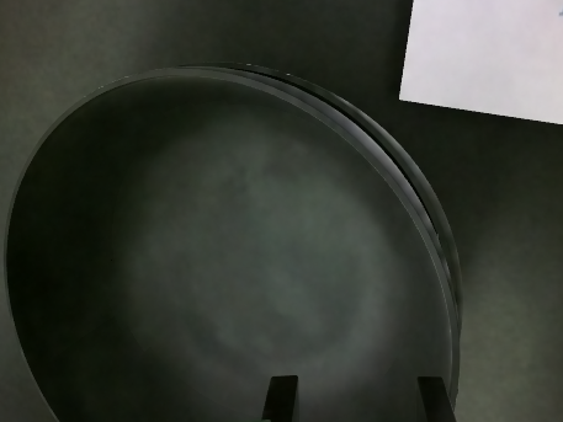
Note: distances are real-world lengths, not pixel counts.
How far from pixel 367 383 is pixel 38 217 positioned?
0.465 ft

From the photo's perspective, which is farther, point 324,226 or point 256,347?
point 256,347

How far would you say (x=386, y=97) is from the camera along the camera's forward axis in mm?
277

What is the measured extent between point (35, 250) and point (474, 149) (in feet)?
0.58

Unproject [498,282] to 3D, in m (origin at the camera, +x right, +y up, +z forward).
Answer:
(0.090, -0.030, 0.275)

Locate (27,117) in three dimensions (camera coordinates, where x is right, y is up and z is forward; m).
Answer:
(-0.125, 0.047, 0.346)

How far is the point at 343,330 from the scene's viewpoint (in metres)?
0.27

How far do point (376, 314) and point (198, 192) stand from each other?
8.9 cm

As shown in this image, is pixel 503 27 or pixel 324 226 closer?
pixel 503 27

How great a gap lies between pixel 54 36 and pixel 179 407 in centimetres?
18.3

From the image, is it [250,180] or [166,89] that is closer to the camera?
[166,89]

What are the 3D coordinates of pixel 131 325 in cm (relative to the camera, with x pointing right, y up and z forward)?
(-6.5, -5.0, 30.1)

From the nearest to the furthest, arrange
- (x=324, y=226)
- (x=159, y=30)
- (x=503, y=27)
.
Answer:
1. (x=503, y=27)
2. (x=324, y=226)
3. (x=159, y=30)

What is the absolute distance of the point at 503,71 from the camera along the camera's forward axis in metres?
0.24

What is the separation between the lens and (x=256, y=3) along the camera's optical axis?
0.29 m

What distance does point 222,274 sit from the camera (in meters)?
0.29

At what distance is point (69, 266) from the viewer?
0.937 ft

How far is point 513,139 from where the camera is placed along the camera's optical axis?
26.2 centimetres

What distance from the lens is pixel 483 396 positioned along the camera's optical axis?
28.7 centimetres

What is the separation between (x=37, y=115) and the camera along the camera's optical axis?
344mm

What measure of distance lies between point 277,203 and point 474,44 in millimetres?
97

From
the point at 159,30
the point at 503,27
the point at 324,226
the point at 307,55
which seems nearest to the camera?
the point at 503,27

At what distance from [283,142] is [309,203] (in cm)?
2.6
